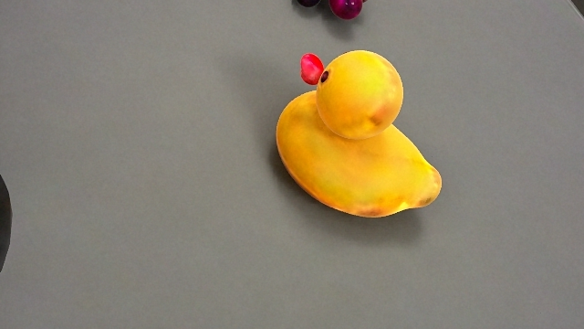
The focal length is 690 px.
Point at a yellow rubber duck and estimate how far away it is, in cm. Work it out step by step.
Position in the image: (390, 177)
Edge pixels: (314, 54), (380, 216)
Size in the image = sqrt((380 - 314)^2 + (216 - 54)^2) = 175 px
Actual size ≈ 8.1 cm
Distance from the camera = focal length * actual size / size in the image = 690 * 8.1 / 175 = 31.9 cm
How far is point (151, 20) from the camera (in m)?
0.356
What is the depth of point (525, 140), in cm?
42.5
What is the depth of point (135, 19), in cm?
35.2
